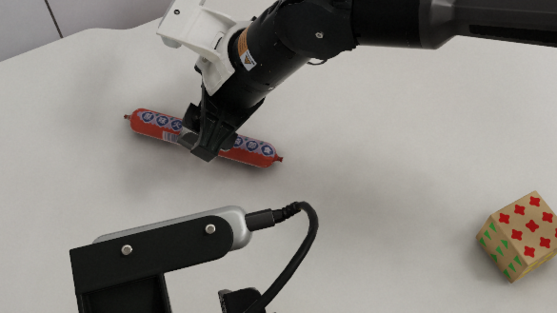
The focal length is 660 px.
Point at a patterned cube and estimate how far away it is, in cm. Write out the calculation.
Location: (514, 229)
Edges: (492, 258), (553, 212)
Span in pixels = √((553 - 492)² + (258 - 212)²) = 76 px
Actual span ≈ 7.5 cm
Distance from the camera = focal length · actual span / span in pixels = 660 · 7.5 / 76 = 65.1 cm
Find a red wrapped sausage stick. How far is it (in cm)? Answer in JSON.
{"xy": [154, 127], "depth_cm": 71.2}
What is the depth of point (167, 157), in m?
0.721
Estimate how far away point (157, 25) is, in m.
0.819
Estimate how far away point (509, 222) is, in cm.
62.3
